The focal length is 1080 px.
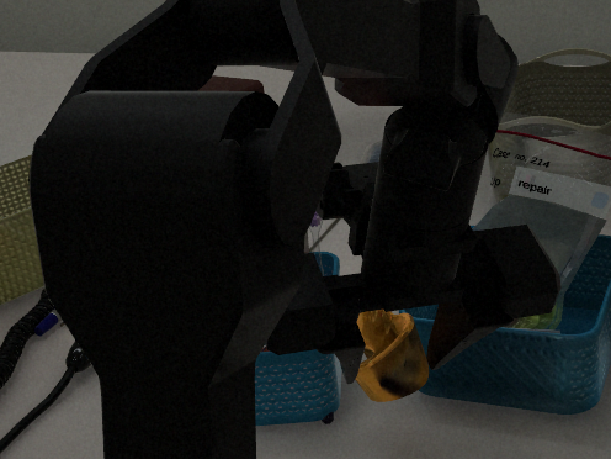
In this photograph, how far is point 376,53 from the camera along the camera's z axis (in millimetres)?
444

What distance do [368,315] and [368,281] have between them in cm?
10.9

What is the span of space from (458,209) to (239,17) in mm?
253

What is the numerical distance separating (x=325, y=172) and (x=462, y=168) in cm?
23.8

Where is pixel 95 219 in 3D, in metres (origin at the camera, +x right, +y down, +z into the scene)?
(-0.061, -0.003, 0.315)

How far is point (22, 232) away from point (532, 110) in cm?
55.8

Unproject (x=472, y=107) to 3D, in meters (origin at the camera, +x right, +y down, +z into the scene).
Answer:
(0.092, -0.067, 0.594)

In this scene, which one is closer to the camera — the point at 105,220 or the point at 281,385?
the point at 105,220

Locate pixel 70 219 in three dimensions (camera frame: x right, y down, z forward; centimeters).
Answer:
(-6.9, -0.3, 31.8)

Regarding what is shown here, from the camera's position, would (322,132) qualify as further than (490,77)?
No

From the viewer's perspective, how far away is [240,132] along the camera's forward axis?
0.31 meters

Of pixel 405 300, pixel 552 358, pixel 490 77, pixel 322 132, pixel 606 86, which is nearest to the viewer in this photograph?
pixel 322 132

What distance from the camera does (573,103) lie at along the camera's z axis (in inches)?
45.82

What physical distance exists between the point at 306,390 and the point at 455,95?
0.32 meters

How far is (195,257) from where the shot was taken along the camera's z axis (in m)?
0.31

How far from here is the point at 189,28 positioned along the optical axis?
0.38 m

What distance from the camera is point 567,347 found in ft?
2.40

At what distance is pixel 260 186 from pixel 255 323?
0.152 feet

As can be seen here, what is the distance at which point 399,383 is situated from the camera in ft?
2.31

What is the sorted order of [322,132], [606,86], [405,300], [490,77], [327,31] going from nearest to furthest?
[322,132] < [327,31] < [490,77] < [405,300] < [606,86]

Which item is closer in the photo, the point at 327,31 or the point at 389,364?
the point at 327,31

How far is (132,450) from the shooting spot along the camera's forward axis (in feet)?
1.10

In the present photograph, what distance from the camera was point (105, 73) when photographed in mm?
361
